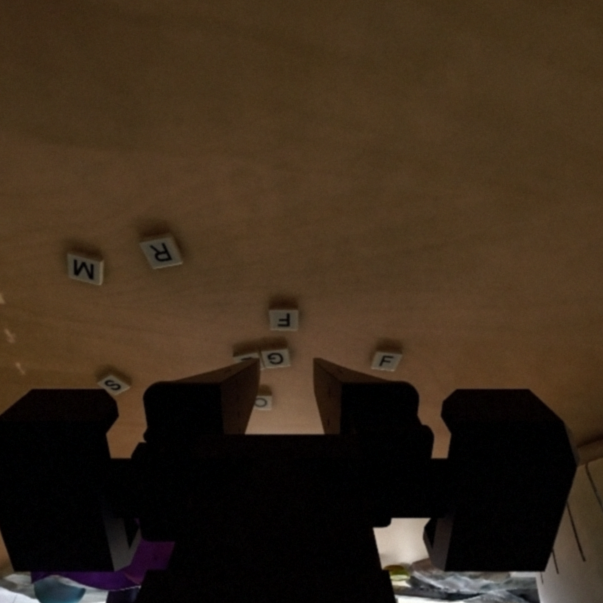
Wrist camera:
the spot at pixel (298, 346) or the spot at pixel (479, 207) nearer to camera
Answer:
spot at pixel (479, 207)
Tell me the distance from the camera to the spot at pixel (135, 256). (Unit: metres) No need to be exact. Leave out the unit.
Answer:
0.21
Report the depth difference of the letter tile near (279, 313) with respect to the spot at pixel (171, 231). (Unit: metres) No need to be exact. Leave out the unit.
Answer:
0.03
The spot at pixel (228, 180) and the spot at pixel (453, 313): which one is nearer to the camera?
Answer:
spot at pixel (228, 180)
